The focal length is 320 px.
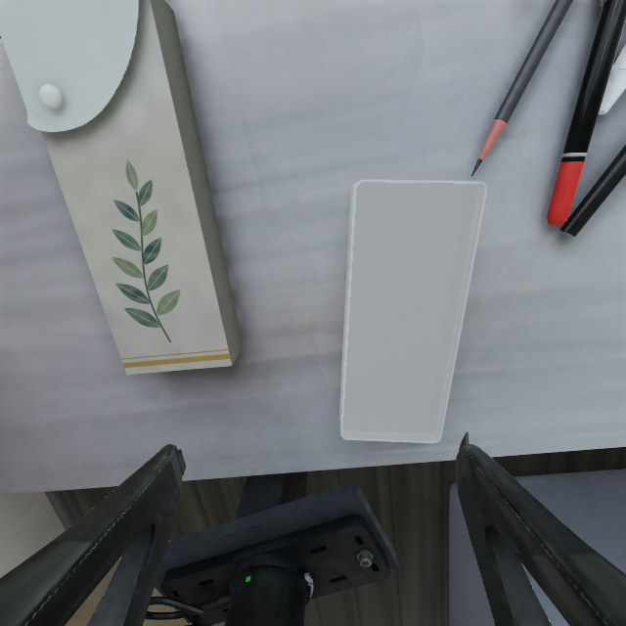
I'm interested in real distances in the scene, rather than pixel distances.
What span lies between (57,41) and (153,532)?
20.2 centimetres

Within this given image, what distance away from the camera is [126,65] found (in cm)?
14.5

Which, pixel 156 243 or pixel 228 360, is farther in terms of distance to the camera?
pixel 228 360

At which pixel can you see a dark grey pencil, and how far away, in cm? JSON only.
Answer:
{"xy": [539, 44], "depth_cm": 15.8}

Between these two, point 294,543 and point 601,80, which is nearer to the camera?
point 601,80

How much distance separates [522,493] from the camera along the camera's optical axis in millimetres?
74

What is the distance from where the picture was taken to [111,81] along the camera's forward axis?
148 millimetres

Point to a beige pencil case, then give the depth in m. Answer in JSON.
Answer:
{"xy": [128, 157], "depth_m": 0.162}

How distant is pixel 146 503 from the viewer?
79 mm

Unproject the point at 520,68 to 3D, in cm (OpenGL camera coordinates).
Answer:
(10.6, 12.4, -16.4)

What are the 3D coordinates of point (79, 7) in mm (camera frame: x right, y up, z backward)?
(-101, 132, -139)

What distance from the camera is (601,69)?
6.14 inches

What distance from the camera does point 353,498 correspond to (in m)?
0.260

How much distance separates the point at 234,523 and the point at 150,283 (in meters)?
0.230

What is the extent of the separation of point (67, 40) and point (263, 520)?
333 mm

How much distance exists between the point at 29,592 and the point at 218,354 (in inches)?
5.81

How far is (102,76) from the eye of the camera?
0.147 metres

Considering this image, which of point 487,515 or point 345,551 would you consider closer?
point 487,515

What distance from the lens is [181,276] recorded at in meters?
0.182

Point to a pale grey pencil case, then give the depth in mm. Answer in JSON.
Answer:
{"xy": [406, 372], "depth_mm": 202}
